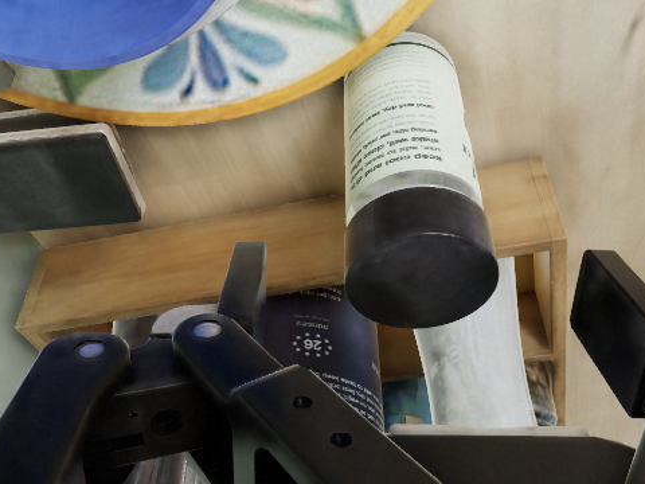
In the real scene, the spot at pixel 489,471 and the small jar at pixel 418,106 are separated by 16 centimeters, point to point.
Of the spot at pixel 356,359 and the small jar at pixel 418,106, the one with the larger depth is the spot at pixel 356,359.
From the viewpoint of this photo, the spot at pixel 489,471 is 9 centimeters away.
